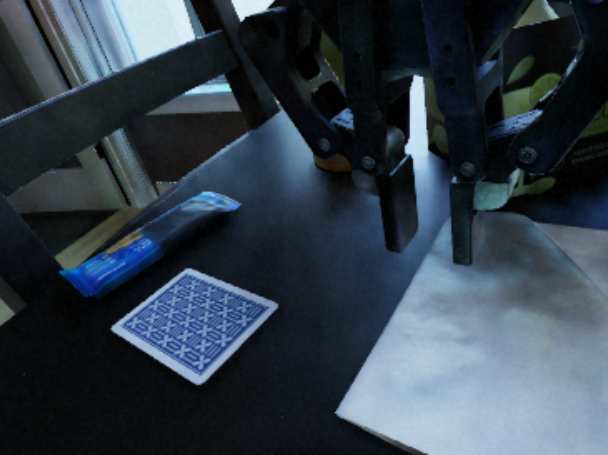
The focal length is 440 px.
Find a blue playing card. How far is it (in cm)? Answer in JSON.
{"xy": [192, 309], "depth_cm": 26.9}
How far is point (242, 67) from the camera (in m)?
0.558
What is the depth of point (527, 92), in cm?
25.4
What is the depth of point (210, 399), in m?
0.213
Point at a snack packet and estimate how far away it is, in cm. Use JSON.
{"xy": [197, 210], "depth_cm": 35.4}
